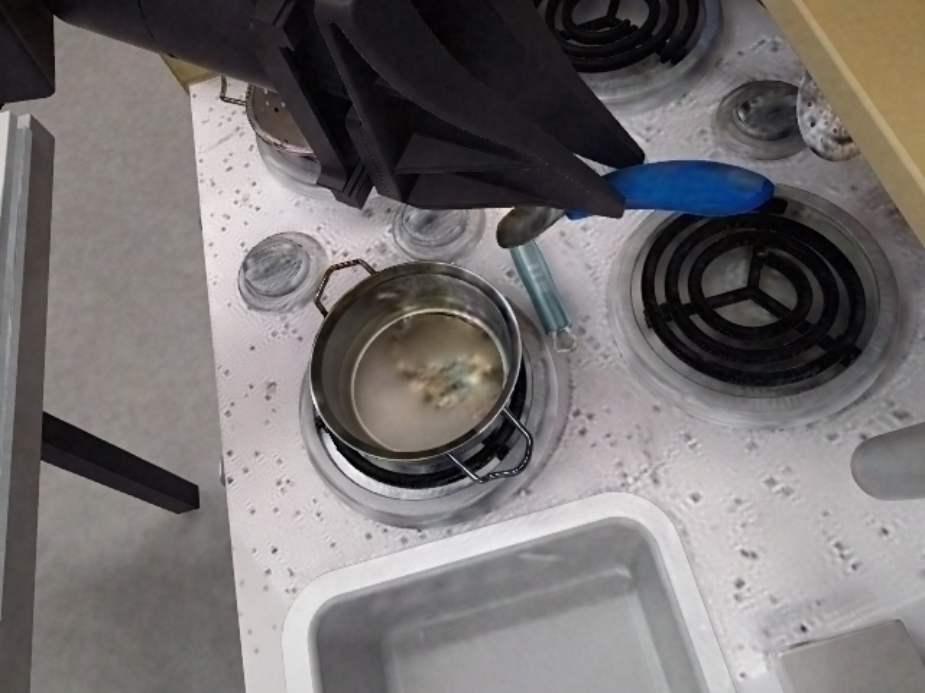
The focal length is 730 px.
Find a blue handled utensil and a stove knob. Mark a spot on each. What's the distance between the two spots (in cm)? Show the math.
Blue handled utensil: pixel (695, 185), depth ≈ 22.5 cm
Stove knob: pixel (272, 267), depth ≈ 40.9 cm
Difference across the image ≈ 17.9 cm
Depth difference = 40.9 - 22.5 = 18.4 cm
Total distance = √(difference across the image² + depth difference²) = √(17.9² + 18.4²) = 25.7 cm
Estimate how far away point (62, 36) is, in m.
1.545
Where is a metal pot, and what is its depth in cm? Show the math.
Position in the image: (437, 412)
Opposite edges: (309, 367), (518, 374)
Apparent span = √((518 - 309)² + (374 - 367)²) = 209 px
True span ≈ 9.8 cm
Distance = focal length · true span / apparent span = 730 · 9.8 / 209 = 34.2 cm
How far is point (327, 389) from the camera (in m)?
0.340
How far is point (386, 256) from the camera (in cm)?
41.6
